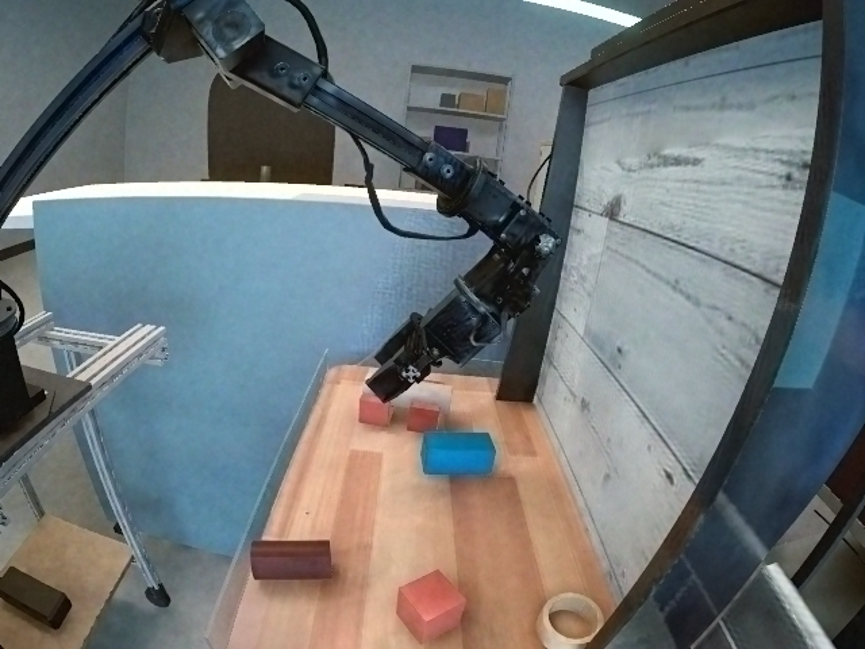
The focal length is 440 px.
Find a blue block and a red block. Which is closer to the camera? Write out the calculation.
Blue block: at (466, 454), depth ≈ 36.2 cm
Red block: at (376, 417), depth ≈ 42.3 cm
Comparison: 36.2 < 42.3
Closer to the camera: blue block
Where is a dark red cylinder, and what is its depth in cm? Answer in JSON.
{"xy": [308, 565], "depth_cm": 23.5}
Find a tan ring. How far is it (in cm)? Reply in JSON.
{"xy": [589, 614], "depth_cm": 22.8}
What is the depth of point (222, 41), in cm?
16.7
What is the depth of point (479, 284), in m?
0.329
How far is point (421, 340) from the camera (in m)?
0.372
